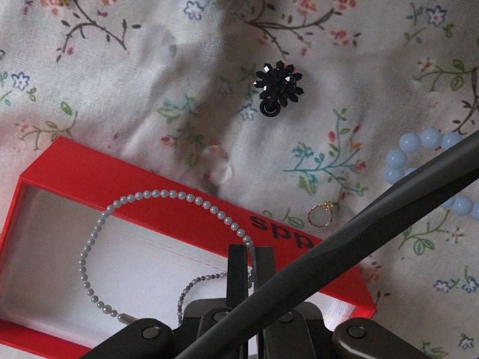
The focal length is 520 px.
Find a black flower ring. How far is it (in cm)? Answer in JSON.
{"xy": [280, 82], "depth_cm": 25.8}
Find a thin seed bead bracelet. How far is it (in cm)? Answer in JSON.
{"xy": [190, 285], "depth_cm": 27.0}
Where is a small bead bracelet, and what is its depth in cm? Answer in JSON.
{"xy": [106, 308], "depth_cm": 19.3}
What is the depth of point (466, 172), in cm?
6.4
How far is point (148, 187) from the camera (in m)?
0.268
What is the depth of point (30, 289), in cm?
27.2
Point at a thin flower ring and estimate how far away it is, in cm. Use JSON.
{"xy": [326, 206], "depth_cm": 29.2}
